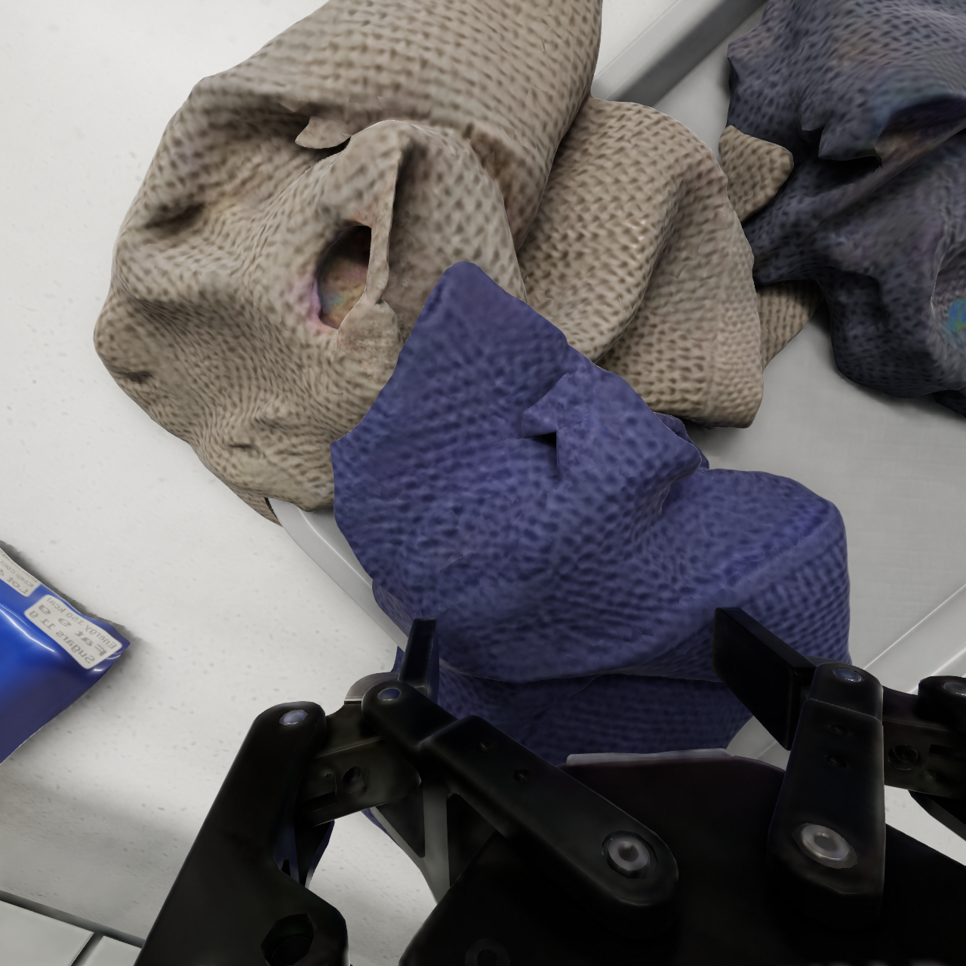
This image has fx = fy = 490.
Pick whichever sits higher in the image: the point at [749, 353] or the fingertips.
the point at [749, 353]
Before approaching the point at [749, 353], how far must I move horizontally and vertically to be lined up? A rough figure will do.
right by 7 cm and up by 9 cm
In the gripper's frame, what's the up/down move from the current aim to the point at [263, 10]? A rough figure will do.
up by 23 cm
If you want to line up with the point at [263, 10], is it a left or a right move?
left
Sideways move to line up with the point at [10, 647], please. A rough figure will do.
left by 21 cm
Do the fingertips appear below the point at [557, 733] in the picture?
no
